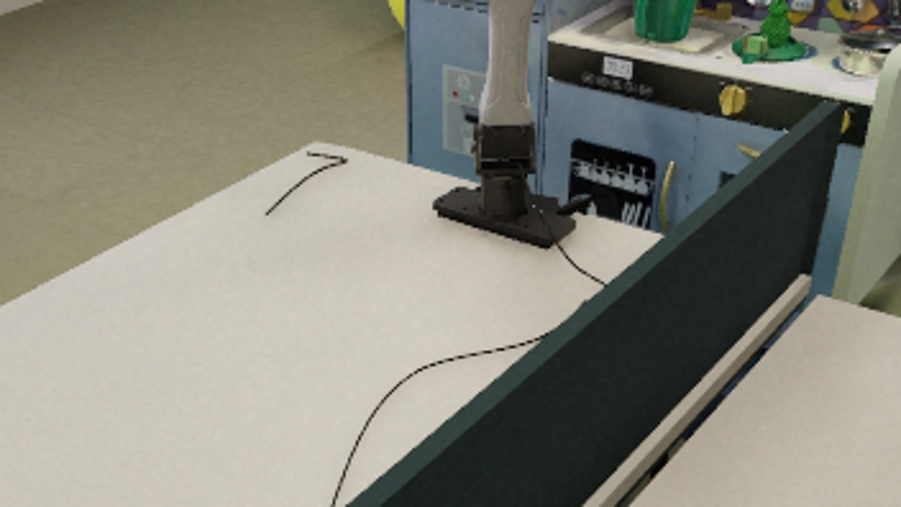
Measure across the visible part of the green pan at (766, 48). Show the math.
Physical size ≈ 10.4 cm
Endpoints: (732, 48), (806, 48)
Size in the image = 806 - 732 = 74 px
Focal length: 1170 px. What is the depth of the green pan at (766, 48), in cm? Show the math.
Distance = focal length × physical size / size in the image = 1170 × 10.4 / 74 = 164.4 cm
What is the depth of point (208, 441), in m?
1.262
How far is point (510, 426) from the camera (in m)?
0.959
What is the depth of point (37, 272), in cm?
314.0
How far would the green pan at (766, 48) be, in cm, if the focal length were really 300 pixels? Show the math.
Distance = focal length × physical size / size in the image = 300 × 10.4 / 74 = 42.2 cm
